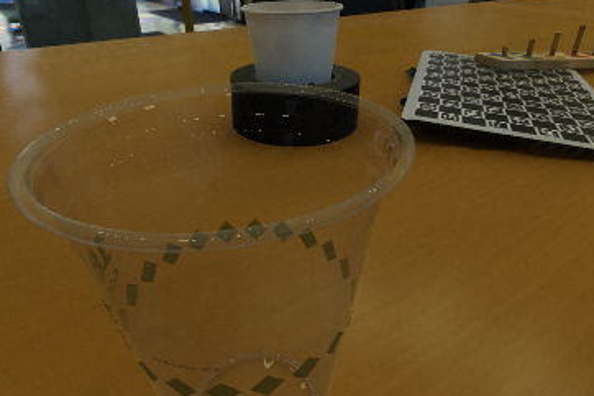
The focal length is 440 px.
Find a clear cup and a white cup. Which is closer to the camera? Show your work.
Clear cup: at (201, 290), depth ≈ 8.4 cm
White cup: at (294, 43), depth ≈ 35.9 cm
Comparison: 8.4 < 35.9
Closer to the camera: clear cup
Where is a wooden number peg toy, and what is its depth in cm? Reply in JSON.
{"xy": [563, 63], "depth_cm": 57.2}
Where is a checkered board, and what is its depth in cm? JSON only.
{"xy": [493, 114], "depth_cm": 39.7}
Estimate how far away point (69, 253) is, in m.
0.243
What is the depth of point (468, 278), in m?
0.222
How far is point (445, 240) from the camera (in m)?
0.251
